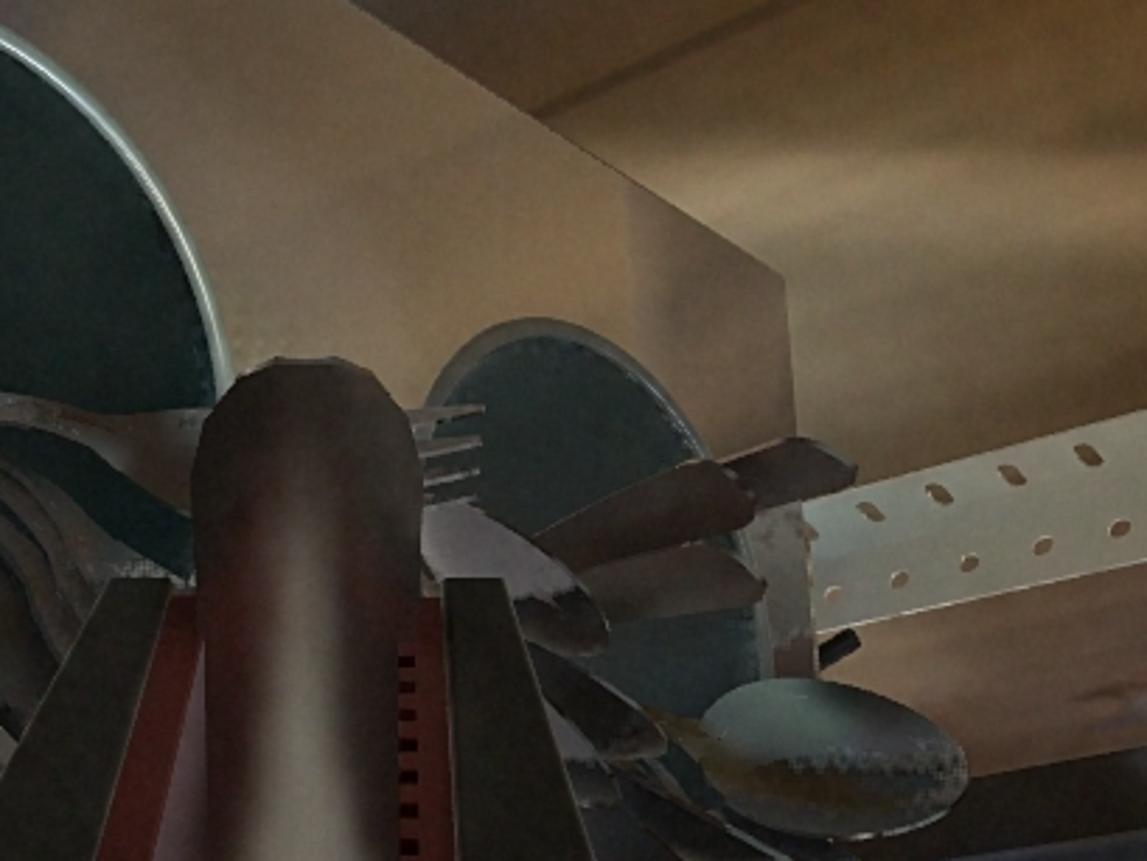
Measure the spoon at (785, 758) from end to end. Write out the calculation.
Real span ≈ 5.8 cm
Endpoints: (687, 758), (964, 758)
Span in pixels = 964 − 687 = 277 px
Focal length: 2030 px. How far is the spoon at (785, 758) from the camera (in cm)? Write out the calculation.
Distance from the camera = focal length × real span ÷ span in pixels = 2030 × 5.8 ÷ 277 = 42.5 cm
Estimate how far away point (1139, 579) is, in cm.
67.4
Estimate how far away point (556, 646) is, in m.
0.343
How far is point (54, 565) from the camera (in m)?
0.314
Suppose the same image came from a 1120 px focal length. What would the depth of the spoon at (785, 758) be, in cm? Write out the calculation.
Distance from the camera = focal length × real span ÷ span in pixels = 1120 × 5.8 ÷ 277 = 23.5 cm
